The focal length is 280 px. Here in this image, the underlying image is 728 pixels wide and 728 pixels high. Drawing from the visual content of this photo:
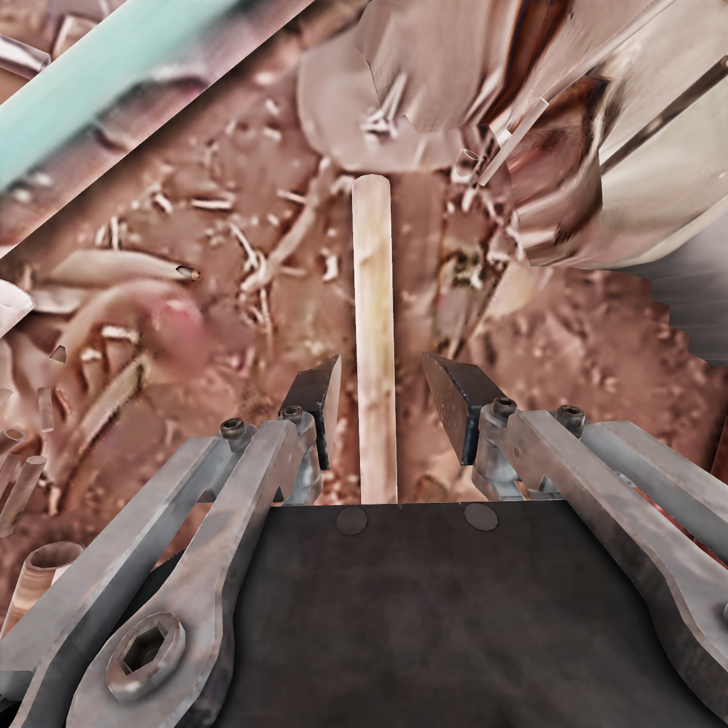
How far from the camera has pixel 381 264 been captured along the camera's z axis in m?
0.128

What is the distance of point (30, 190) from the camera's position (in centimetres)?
11.8

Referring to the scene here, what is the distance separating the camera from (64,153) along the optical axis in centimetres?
11.6

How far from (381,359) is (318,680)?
109 mm

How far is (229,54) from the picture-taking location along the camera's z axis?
0.124 metres

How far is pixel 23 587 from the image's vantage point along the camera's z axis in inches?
5.18

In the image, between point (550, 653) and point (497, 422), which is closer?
point (550, 653)

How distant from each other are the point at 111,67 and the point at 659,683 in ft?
0.687

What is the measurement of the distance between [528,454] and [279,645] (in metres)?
0.047

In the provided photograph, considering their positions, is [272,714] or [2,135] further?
[2,135]

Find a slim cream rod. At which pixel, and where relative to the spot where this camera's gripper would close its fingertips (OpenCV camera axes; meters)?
(379,414), offset (-0.001, 0.026, -0.001)

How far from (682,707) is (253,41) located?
0.717ft

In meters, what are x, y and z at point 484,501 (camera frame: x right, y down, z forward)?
(0.019, 0.022, 0.044)

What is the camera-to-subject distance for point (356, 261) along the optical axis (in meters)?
0.132

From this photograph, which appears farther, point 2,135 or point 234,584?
point 2,135

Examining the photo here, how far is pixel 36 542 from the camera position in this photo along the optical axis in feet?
0.503

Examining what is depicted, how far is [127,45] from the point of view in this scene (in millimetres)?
108

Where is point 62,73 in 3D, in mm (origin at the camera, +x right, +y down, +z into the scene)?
(-116, -111, 107)
